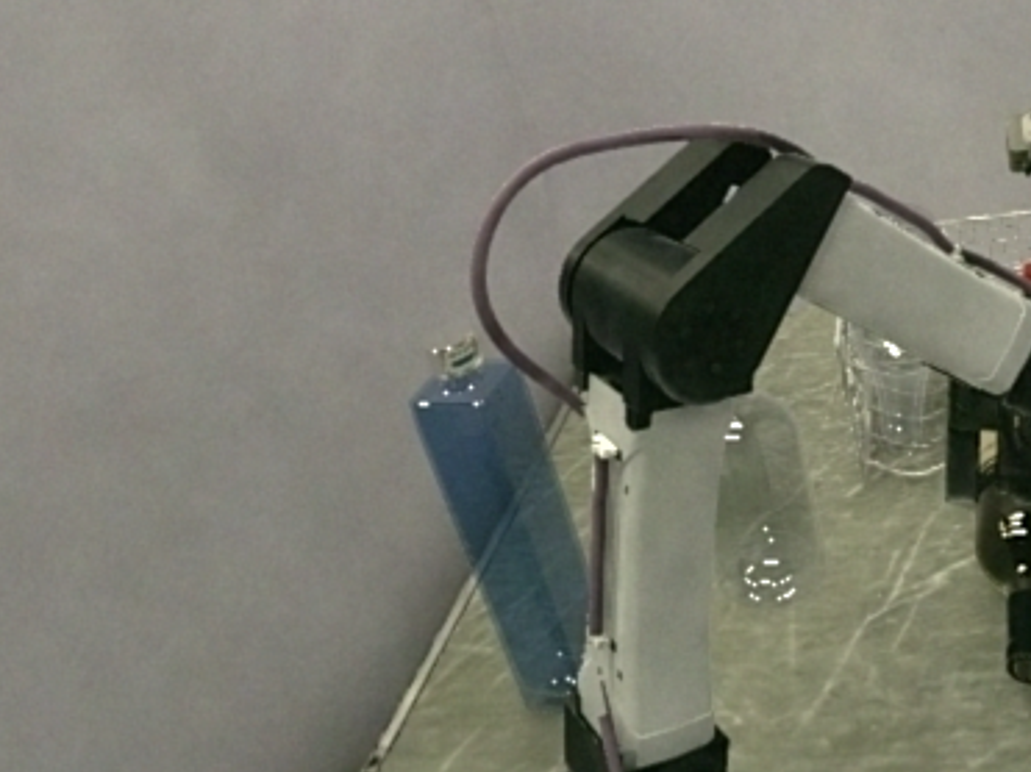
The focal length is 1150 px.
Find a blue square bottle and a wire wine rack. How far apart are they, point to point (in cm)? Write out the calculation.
Blue square bottle: pixel (543, 645), depth ≈ 81.3 cm
Wire wine rack: pixel (843, 359), depth ≈ 94.2 cm
Offset across the image ≈ 30.6 cm
Depth offset = 94.2 − 81.3 = 12.9 cm
Straight-line distance = √(offset across the image² + depth offset²) = √(30.6² + 12.9²) = 33.2 cm
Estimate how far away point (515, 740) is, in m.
0.840
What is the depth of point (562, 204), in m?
1.335
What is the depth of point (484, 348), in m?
1.157
